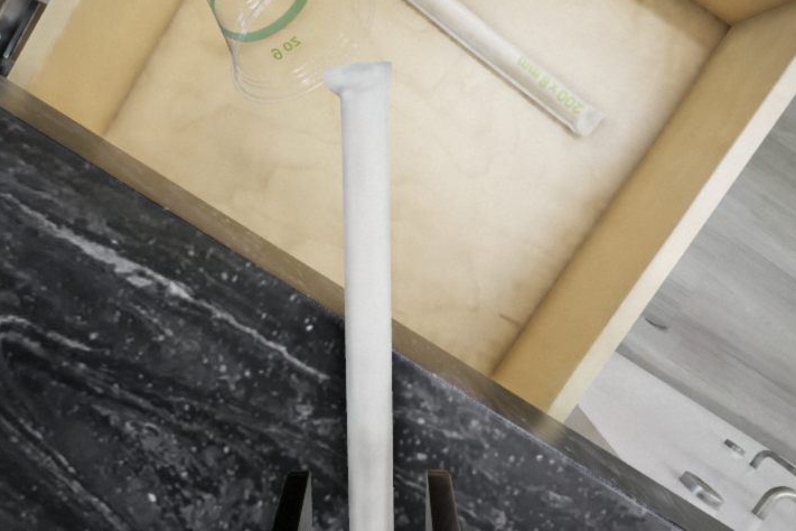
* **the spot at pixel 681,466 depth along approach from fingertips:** 16.7 centimeters
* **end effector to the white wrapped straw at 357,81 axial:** 3.4 centimeters
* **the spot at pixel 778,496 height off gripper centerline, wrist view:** Down: 12.7 centimeters
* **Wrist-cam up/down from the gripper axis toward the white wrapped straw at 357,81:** Up
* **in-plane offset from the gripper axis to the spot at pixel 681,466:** Right: 21.1 centimeters, then down: 11.1 centimeters
